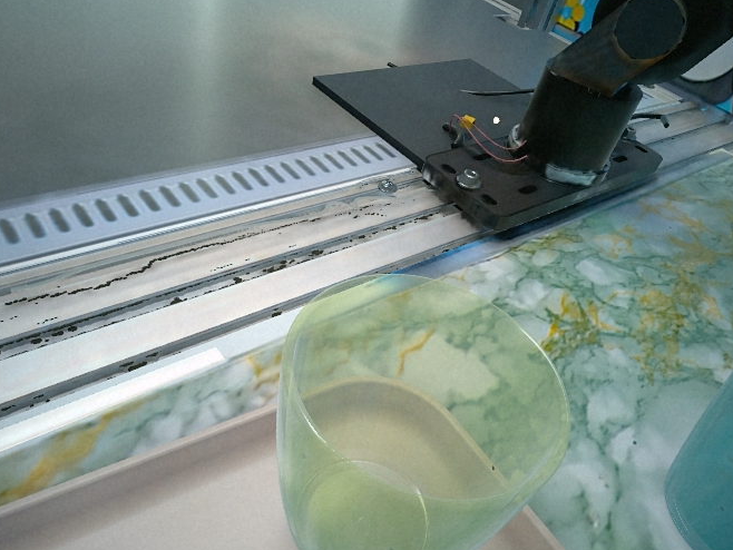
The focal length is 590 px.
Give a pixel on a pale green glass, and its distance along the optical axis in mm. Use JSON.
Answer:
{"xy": [375, 382], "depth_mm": 198}

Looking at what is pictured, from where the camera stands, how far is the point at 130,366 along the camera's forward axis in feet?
0.762

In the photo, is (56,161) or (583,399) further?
(56,161)

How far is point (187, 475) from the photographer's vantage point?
0.195 metres

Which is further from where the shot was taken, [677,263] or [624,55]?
[677,263]

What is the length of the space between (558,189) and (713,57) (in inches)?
14.28

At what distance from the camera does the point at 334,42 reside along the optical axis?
53.3 centimetres

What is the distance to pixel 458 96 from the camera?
484 mm

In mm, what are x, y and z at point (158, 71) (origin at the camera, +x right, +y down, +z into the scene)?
(-147, -143, 418)

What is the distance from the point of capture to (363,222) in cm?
33.7

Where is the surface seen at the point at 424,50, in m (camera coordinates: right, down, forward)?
(0.055, -0.212, 0.568)

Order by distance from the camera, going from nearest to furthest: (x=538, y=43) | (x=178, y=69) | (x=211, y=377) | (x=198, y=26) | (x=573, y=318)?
(x=211, y=377), (x=573, y=318), (x=178, y=69), (x=198, y=26), (x=538, y=43)

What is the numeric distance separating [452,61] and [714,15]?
26.5 centimetres

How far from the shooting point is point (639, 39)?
12.60 inches

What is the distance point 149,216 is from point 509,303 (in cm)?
18.9

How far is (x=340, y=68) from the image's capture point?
1.614 feet

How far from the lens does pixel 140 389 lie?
0.222 m

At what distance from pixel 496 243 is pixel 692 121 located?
360 mm
